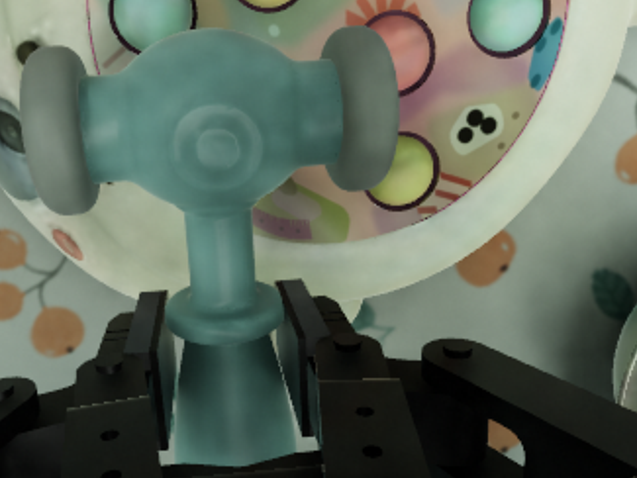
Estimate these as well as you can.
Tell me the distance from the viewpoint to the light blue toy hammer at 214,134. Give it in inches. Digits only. 5
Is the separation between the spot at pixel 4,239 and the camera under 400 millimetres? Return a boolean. true
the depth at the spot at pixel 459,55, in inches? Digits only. 8
